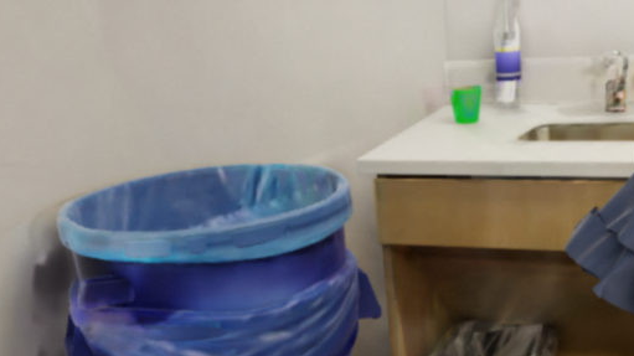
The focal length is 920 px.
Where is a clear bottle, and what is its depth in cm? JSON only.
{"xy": [510, 52], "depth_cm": 218.0}
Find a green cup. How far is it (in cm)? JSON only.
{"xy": [463, 101], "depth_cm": 205.7}
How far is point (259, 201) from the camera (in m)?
2.018
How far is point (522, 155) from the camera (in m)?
1.729
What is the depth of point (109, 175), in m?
1.996
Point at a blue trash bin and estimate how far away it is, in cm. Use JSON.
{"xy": [207, 310], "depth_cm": 156.7}
